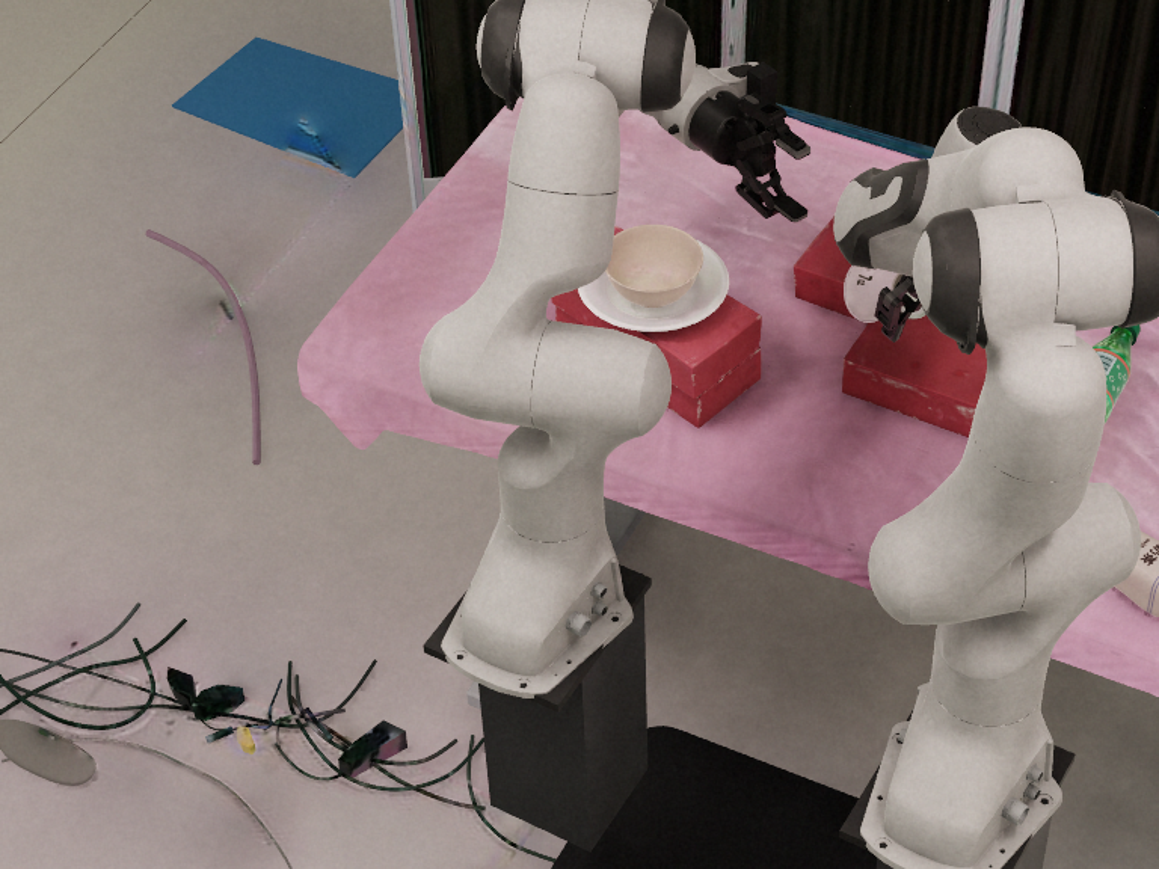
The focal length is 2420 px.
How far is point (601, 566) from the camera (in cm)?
259.1
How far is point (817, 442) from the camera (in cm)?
283.4
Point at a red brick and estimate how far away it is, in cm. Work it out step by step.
Pixel: (679, 405)
Opposite edges: (673, 411), (760, 374)
Apparent size = sqrt((760 - 673)**2 + (411 - 374)**2) = 95 px
Physical size ~ 11.9 cm
Distance = focal length * physical size / apparent size = 2420 * 11.9 / 95 = 303.1 cm
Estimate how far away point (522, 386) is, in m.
2.395
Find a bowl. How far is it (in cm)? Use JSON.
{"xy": [663, 266], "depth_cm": 287.3}
